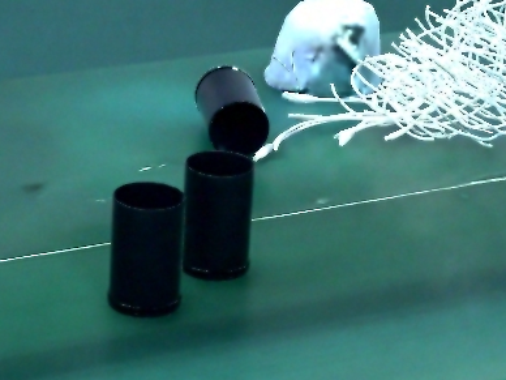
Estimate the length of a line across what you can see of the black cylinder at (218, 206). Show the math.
Actual size ≈ 11.6 cm
Edges: (217, 281), (220, 150)
Size in the image = √((220 - 217)² + (281 - 150)²) = 131 px
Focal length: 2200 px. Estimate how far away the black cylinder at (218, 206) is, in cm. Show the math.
Depth = focal length · actual size / size in the image = 2200 · 11.6 / 131 = 194.8 cm
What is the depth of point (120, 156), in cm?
216.7
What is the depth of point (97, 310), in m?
1.85
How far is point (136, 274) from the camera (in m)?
1.83
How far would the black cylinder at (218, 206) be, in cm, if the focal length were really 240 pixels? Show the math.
Depth = focal length · actual size / size in the image = 240 · 11.6 / 131 = 21.3 cm
